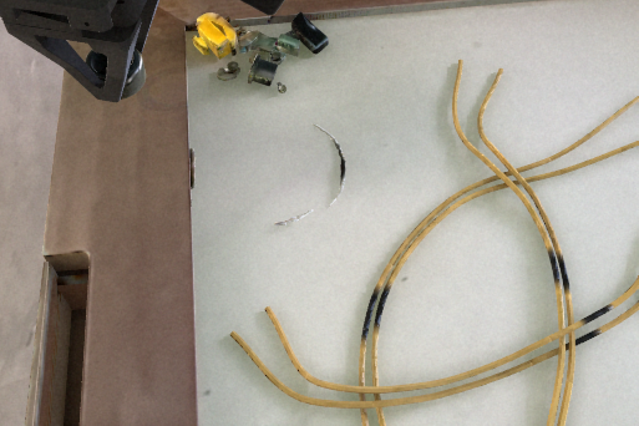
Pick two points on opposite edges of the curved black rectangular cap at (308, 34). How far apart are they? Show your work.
True span ≈ 3.1 cm
Opposite edges: (292, 19), (323, 48)
Span in the image = √((323 - 292)² + (48 - 19)²) = 42 px
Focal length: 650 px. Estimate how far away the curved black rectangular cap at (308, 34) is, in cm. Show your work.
Distance = focal length × true span / span in the image = 650 × 3.1 / 42 = 48.0 cm
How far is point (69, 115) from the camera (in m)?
0.441
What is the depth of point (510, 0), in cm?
49.6
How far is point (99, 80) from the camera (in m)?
0.378
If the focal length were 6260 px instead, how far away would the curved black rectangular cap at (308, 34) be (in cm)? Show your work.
Distance = focal length × true span / span in the image = 6260 × 3.1 / 42 = 462.0 cm
